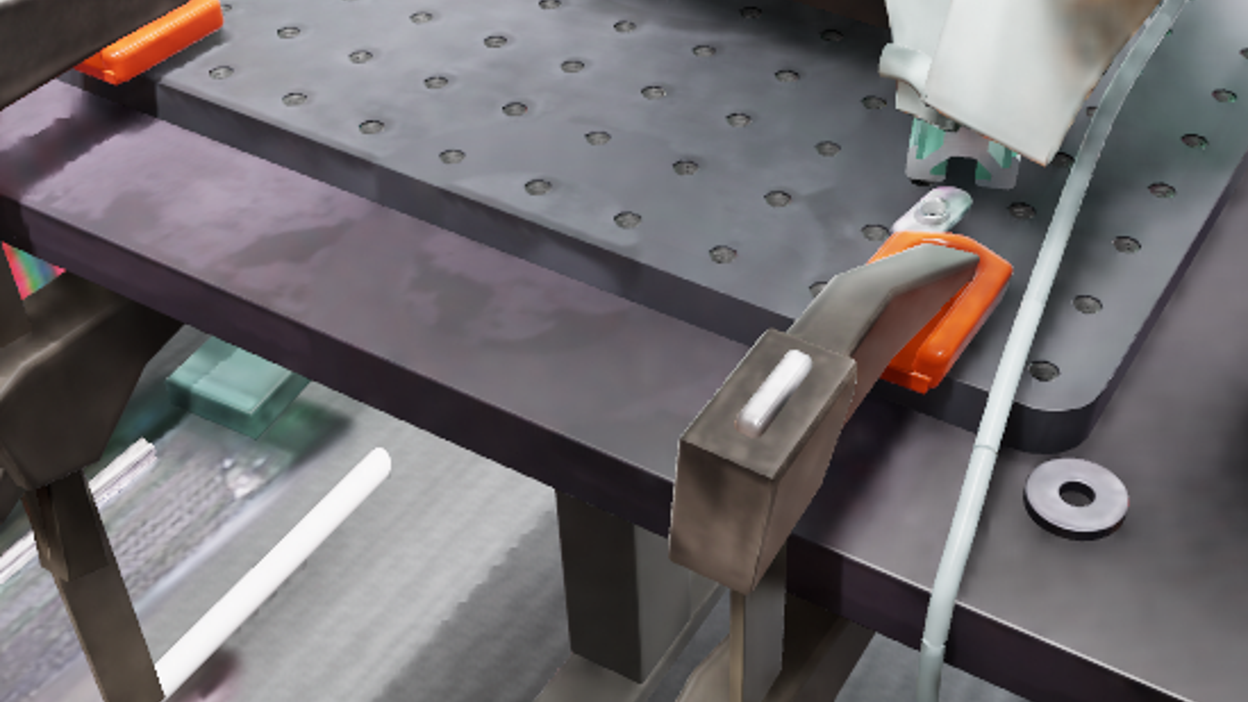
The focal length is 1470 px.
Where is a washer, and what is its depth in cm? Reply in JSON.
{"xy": [1049, 491], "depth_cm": 28.7}
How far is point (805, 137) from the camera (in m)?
0.36
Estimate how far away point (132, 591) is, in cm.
136.8
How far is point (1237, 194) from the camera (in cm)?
37.0
